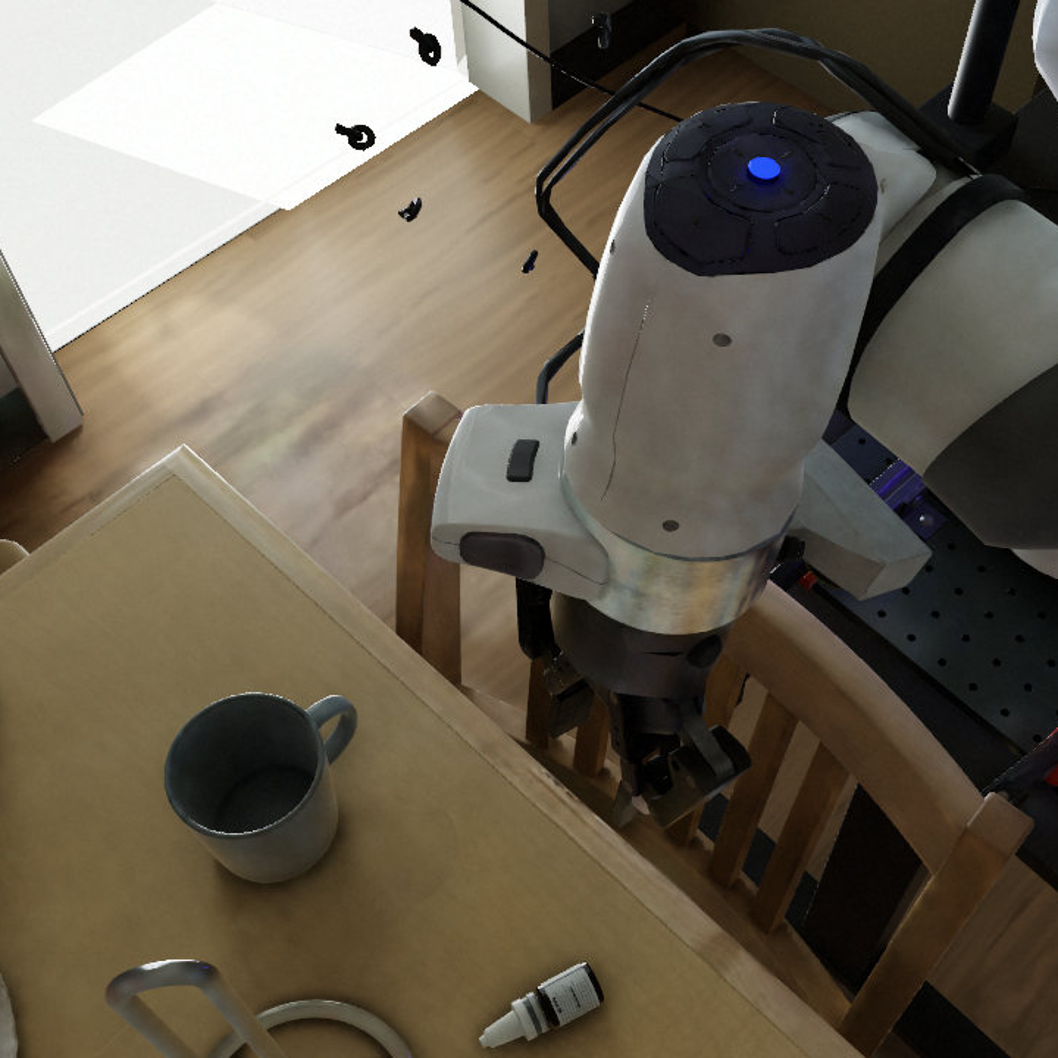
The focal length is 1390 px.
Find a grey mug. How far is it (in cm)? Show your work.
Pixel: (265, 803)
Edge pixels: (234, 873), (271, 693)
Span in the image = √((271 - 234)² + (873 - 693)²) = 184 px
Actual span ≈ 10.9 cm
Distance from the camera = focal length × actual span / span in the image = 1390 × 10.9 / 184 = 82.3 cm
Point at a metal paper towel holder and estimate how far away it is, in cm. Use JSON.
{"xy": [224, 991], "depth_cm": 51.9}
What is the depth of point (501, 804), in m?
0.862
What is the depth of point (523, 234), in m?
2.208
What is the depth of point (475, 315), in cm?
211.2
